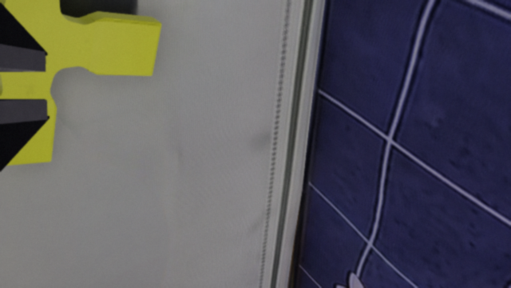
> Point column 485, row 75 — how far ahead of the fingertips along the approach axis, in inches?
5.1 in
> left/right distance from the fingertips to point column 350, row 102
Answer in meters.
0.126 m right
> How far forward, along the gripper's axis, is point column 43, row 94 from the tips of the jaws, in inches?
3.5 in
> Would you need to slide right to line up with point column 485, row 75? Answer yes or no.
yes
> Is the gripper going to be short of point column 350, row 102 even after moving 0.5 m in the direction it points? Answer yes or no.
no
